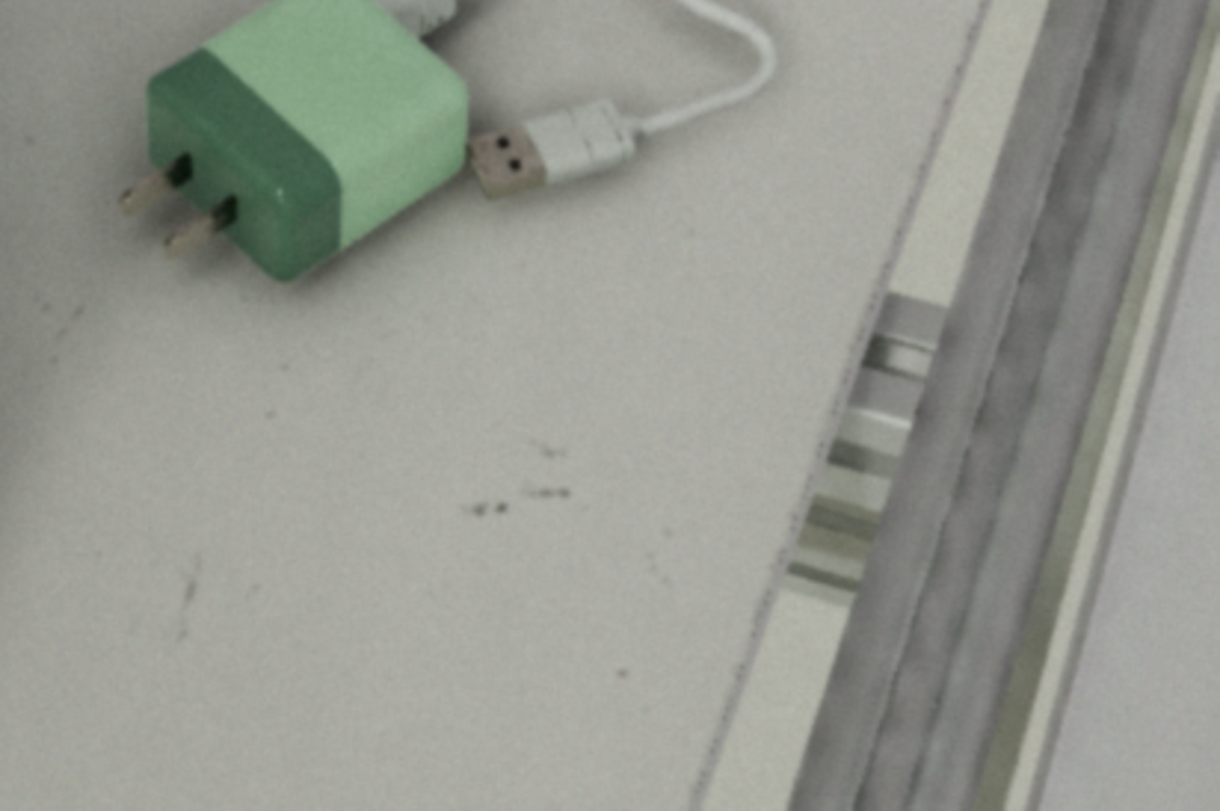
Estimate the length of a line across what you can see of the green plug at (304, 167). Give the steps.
Real size ≈ 4.5 cm
Opposite edges: (217, 35), (354, 242)
Size in the image = √((354 - 217)² + (242 - 35)²) = 248 px
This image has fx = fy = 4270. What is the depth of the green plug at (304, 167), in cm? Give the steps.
Distance = focal length × real size / size in the image = 4270 × 4.5 / 248 = 77.5 cm
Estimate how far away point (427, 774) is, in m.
0.71
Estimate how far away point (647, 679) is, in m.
0.72
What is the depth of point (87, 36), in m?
0.81
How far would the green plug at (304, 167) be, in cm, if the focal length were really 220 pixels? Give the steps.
Distance = focal length × real size / size in the image = 220 × 4.5 / 248 = 4.0 cm
